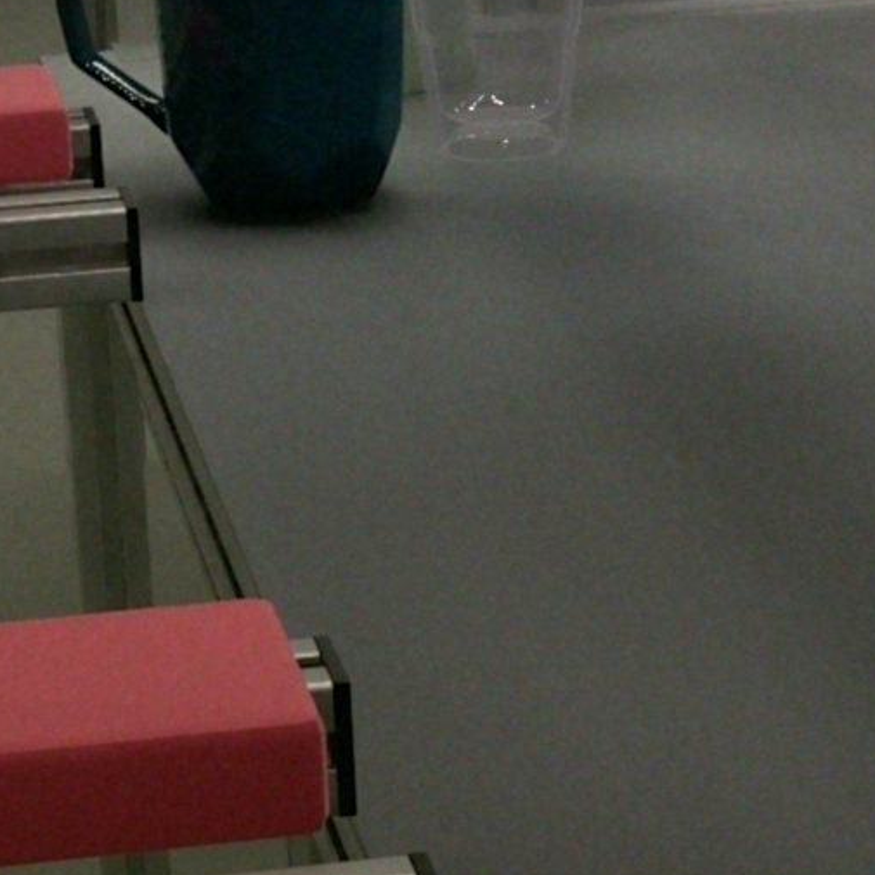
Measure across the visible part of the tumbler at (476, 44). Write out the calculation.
Physical span ≈ 5.6 cm
Edges: (415, 44), (576, 44)
Span in the image = 576 - 415 = 161 px
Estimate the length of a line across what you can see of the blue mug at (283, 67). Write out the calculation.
Physical span ≈ 11.4 cm
Edges: (78, 67), (403, 67)
Span in the image = 403 - 78 = 325 px
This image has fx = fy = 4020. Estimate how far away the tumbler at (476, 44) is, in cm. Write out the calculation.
Depth = focal length * physical span / span in the image = 4020 * 5.6 / 161 = 139.8 cm
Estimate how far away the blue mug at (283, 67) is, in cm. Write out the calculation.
Depth = focal length * physical span / span in the image = 4020 * 11.4 / 325 = 141.0 cm
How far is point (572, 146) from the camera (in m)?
1.416
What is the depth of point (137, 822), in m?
0.740
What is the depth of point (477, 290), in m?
1.236
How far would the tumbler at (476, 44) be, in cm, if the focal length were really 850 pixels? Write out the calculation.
Depth = focal length * physical span / span in the image = 850 * 5.6 / 161 = 29.6 cm
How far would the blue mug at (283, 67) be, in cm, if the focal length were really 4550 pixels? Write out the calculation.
Depth = focal length * physical span / span in the image = 4550 * 11.4 / 325 = 159.6 cm
